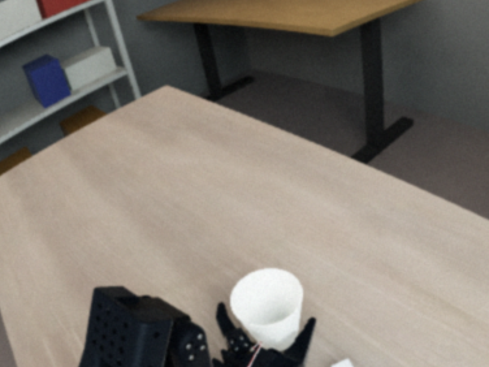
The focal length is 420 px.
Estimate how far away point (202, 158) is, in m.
0.759
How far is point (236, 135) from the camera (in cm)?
80.6
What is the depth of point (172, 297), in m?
0.505
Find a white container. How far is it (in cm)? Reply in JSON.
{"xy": [280, 306], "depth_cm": 45.1}
